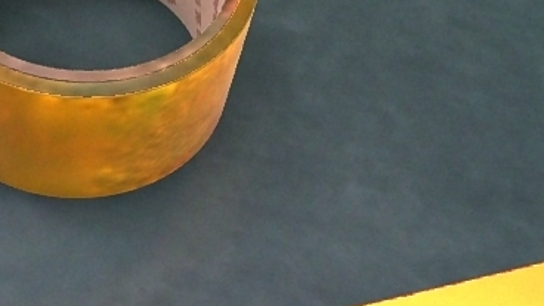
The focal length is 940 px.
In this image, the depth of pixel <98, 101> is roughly 21.0 centimeters.
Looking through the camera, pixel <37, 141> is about 22.3 centimeters away.
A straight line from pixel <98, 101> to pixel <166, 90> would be 1.7 centimeters long.
